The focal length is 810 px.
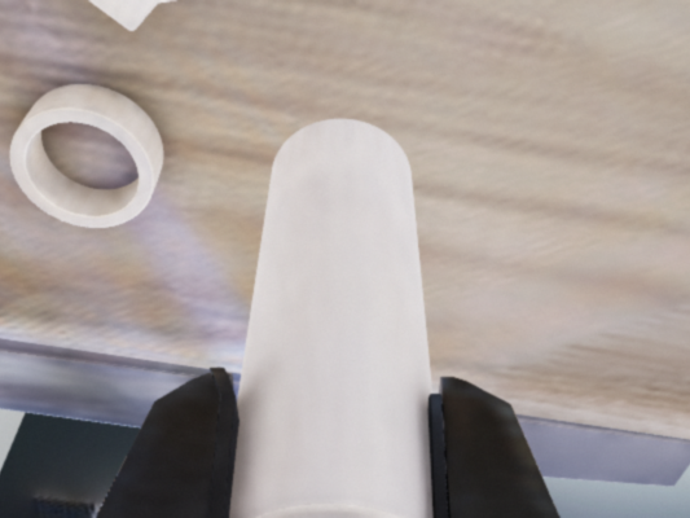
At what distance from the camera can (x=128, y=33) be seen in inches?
9.09

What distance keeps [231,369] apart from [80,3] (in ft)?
0.487

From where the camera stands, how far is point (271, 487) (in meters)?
0.098

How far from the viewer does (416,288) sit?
13.6 centimetres

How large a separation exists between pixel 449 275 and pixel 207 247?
8.5 centimetres

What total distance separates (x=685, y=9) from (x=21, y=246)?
0.223 meters

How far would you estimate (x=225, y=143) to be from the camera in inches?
9.95

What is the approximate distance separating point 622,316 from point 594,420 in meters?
0.058

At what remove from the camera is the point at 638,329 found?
0.980 feet

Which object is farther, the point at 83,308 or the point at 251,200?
the point at 83,308

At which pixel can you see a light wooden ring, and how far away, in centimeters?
(82,202), 25.7 centimeters

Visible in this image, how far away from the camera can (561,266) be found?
28.1 cm

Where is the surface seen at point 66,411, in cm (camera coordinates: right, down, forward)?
(-11.1, 6.1, 32.5)

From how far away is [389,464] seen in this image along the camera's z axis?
100 mm

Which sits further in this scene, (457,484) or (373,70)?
(373,70)

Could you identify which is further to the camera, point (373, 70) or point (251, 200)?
point (251, 200)

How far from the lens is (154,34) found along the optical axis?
0.231 metres

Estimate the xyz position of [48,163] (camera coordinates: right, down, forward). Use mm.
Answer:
(-93, -30, 256)
